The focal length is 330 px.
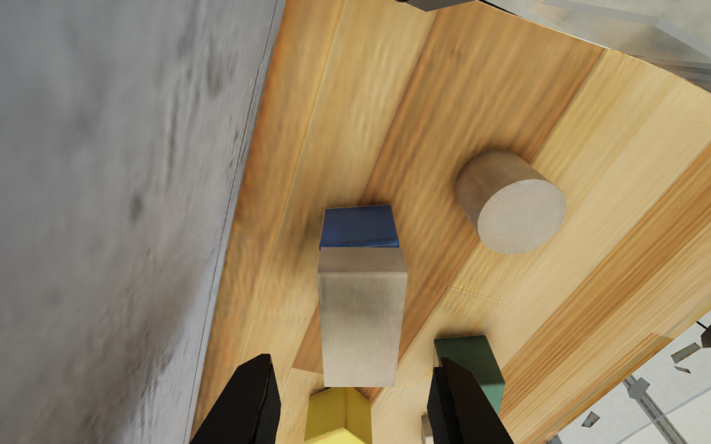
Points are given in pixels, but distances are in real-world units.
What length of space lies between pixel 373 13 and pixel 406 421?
0.242 m

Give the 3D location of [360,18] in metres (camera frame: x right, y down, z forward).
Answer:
(0.002, -0.067, 0.107)

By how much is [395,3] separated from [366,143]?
46mm

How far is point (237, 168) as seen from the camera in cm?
11.9

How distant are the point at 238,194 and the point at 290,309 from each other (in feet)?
0.229

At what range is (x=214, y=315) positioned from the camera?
0.175 m

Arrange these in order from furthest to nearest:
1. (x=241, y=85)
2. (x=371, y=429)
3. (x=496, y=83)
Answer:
1. (x=371, y=429)
2. (x=496, y=83)
3. (x=241, y=85)

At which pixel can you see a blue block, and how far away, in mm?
(352, 231), 123 mm

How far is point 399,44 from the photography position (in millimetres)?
111

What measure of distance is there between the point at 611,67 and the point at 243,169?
13.9 centimetres

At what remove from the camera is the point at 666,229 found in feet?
0.489

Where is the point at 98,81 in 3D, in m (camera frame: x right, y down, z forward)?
(-0.027, -0.015, 0.034)

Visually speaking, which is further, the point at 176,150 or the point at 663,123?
the point at 663,123

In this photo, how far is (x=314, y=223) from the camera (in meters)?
0.147

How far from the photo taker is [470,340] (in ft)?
0.590

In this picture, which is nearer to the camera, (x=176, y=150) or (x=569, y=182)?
(x=176, y=150)

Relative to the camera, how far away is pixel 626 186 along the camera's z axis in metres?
0.138

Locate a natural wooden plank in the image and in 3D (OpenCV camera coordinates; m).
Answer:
(371, 275), at (0.005, 0.017, 0.104)

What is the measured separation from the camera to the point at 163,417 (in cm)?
13.0

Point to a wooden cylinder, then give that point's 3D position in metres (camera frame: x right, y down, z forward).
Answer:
(500, 193), at (0.047, -0.009, 0.105)
